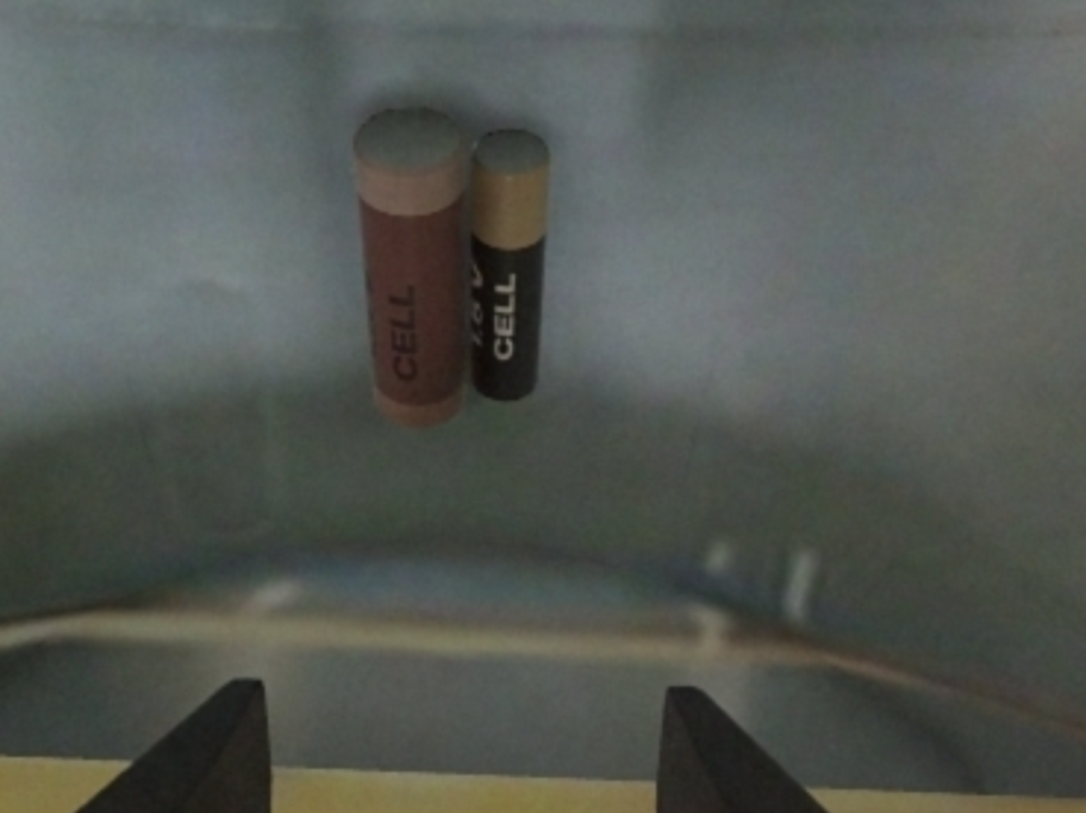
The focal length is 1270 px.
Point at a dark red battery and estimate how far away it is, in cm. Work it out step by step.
Position in the image: (431, 298)
Opposite edges: (362, 266), (464, 266)
Span in pixels = 464 − 362 = 102 px
Physical span ≈ 1.4 cm
Distance = focal length × physical span ÷ span in pixels = 1270 × 1.4 ÷ 102 = 17.4 cm
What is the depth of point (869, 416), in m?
0.180
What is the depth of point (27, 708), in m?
0.215
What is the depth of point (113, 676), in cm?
21.9
